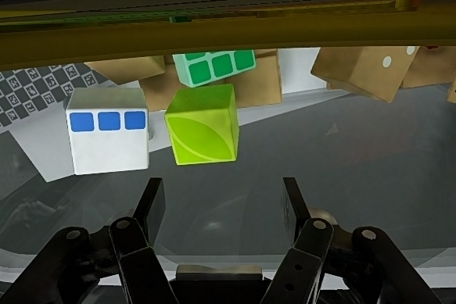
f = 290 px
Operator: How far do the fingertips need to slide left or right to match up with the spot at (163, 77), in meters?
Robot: left by 0.071
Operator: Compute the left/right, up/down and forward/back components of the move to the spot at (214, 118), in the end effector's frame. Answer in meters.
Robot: left by 0.008, up by 0.014 and forward by 0.080
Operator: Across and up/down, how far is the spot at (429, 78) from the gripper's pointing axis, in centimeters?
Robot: right by 20.5 and up by 3.3
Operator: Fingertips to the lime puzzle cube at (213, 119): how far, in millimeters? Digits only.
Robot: 82
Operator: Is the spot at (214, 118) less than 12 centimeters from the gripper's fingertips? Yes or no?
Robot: yes
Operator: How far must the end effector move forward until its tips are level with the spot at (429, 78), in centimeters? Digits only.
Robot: 14.8
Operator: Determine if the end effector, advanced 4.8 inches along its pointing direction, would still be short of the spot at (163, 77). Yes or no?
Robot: yes
